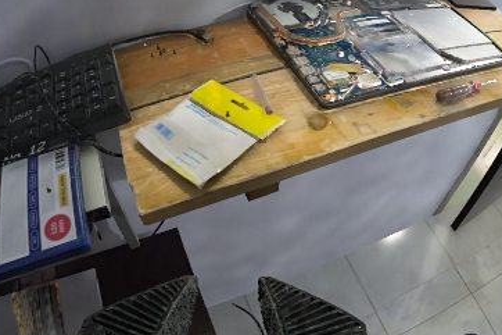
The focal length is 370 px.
[INFO] the open black laptop at 329,20 left-right relation to gripper: Right.
[INFO] TCP lateral offset to the flat blue-white box at 11,207: 227 mm to the left.
[INFO] the open black laptop at 329,20 up/down offset (gripper frame): 154 mm up.
[INFO] end effector to the open black laptop at 329,20 axial: 384 mm.
[INFO] jaw tips to the flat blue-white box at 11,207 forward along the approach axis: 170 mm.
[INFO] the spot at pixel 133,143 gripper-relative location: 107 mm to the left, 13 mm up and 229 mm forward.
